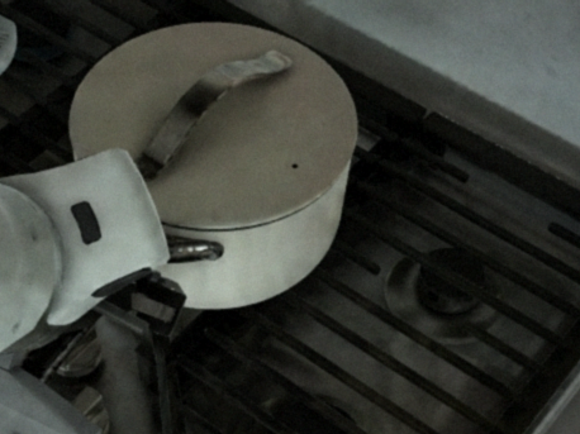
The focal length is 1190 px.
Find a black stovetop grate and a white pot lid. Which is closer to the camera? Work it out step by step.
Black stovetop grate: at (505, 162), depth ≈ 105.8 cm
White pot lid: at (238, 151), depth ≈ 80.9 cm
Depths: 80.9 < 105.8
Closer to the camera: white pot lid
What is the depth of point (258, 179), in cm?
79.5
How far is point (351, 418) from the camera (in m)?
0.923
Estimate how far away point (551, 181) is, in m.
1.045
